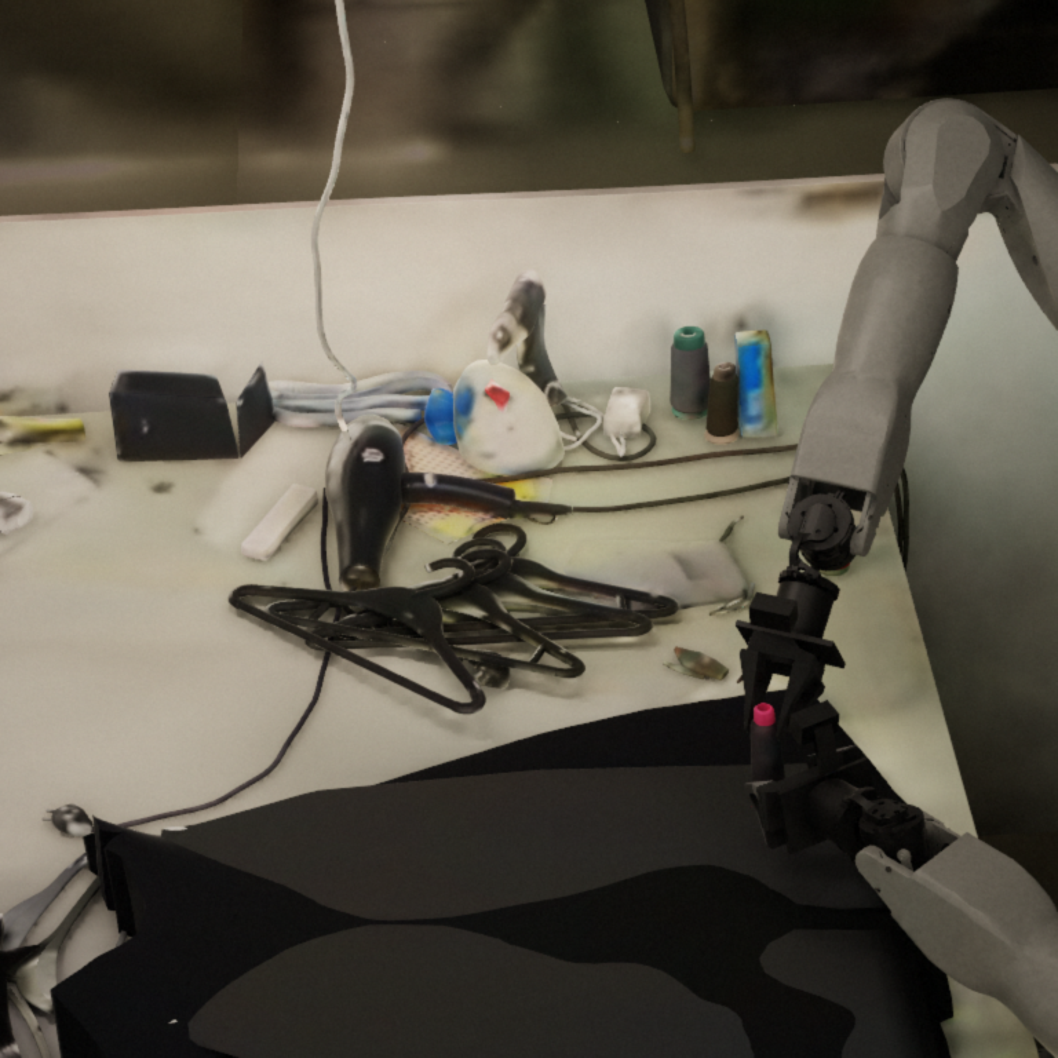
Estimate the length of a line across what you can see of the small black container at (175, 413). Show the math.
True size ≈ 20.5 cm
Endpoints: (111, 417), (273, 408)
Apparent size = sqrt((273 - 111)^2 + (417 - 408)^2) = 162 px
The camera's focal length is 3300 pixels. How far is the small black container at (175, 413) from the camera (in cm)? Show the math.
Depth = focal length * true size / apparent size = 3300 * 20.5 / 162 = 417.6 cm
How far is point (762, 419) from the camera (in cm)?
406.0
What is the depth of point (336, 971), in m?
3.186
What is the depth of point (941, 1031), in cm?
318.3
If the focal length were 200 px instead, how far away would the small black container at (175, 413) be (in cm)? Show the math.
Depth = focal length * true size / apparent size = 200 * 20.5 / 162 = 25.3 cm
